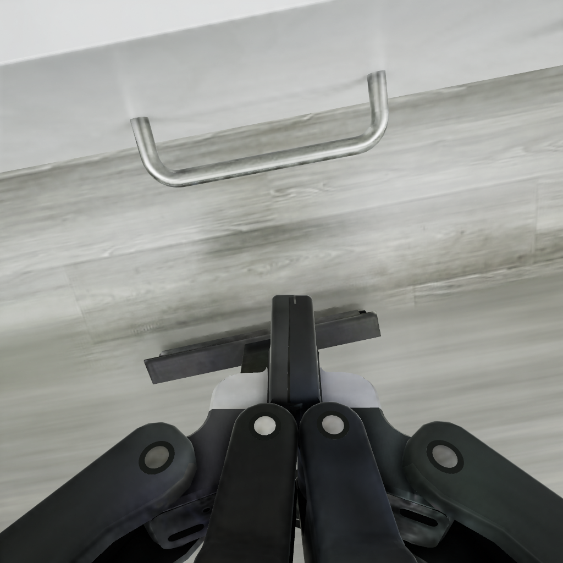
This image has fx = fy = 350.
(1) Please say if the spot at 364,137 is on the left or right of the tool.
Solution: Should be right.
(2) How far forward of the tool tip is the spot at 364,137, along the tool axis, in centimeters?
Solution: Approximately 7.8 cm.
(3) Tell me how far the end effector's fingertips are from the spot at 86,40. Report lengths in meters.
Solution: Around 0.084 m to the spot at 86,40.
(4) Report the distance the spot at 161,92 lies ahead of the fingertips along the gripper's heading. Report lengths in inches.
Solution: 2.0 in.
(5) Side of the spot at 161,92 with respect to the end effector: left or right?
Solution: Looks like left.
